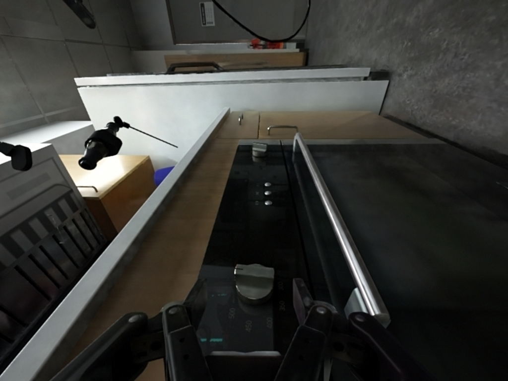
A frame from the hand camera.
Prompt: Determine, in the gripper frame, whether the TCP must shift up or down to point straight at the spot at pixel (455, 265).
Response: The gripper should go down.

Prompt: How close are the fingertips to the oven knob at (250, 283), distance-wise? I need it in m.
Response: About 0.037 metres straight-line.

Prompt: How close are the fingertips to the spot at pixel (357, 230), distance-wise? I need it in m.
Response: About 0.192 metres straight-line.

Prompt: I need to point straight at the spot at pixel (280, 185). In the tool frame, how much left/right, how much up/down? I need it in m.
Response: Move 0.054 metres right and 0.078 metres up.

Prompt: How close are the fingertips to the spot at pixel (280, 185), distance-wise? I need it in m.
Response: About 0.245 metres straight-line.

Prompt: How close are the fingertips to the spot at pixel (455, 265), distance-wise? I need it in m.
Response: About 0.245 metres straight-line.

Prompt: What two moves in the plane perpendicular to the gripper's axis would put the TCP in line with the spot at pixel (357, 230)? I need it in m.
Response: Go 0.149 metres right and 0.016 metres up.

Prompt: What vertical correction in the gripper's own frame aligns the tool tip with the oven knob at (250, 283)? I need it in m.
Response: Shift 0.016 metres down.

